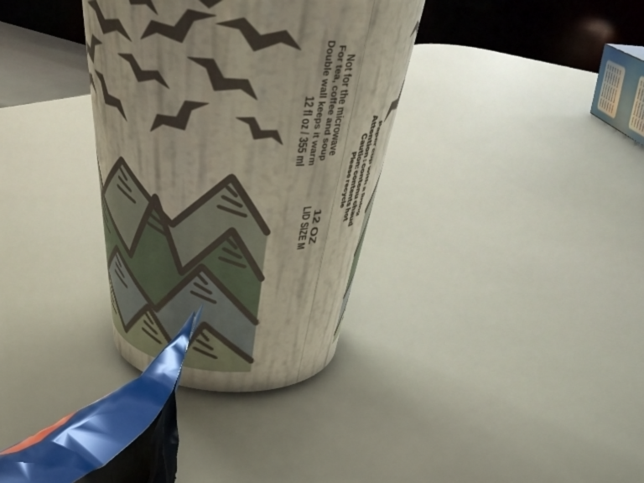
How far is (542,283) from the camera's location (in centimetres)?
31.3

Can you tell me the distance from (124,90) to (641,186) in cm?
29.8

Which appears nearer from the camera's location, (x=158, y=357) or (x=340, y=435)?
(x=158, y=357)

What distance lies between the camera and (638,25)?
121.6 centimetres

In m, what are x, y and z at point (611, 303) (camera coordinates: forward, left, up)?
(0.302, -0.093, -0.020)

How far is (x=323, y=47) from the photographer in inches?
7.55

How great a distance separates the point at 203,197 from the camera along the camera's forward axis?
0.668 ft

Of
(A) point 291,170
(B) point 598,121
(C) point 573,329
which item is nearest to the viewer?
(A) point 291,170

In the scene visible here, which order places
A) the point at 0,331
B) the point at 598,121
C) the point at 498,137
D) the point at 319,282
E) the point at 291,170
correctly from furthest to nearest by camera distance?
1. the point at 598,121
2. the point at 498,137
3. the point at 0,331
4. the point at 319,282
5. the point at 291,170

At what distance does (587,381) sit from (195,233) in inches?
4.56

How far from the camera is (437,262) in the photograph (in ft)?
1.049

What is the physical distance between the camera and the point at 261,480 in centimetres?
19.8

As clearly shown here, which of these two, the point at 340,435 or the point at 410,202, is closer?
the point at 340,435

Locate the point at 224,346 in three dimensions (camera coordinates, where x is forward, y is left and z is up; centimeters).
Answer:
(22.2, 2.3, -2.5)

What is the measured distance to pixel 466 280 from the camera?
1.011 ft

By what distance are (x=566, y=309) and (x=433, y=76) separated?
34.9cm

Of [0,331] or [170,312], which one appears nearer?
[170,312]

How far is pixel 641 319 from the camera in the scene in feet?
0.964

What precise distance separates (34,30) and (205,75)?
1.823m

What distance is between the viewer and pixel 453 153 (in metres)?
0.451

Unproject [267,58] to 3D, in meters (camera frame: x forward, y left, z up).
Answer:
(0.189, 0.011, 0.037)

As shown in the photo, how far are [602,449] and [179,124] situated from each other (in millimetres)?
124

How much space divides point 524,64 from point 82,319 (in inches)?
20.15
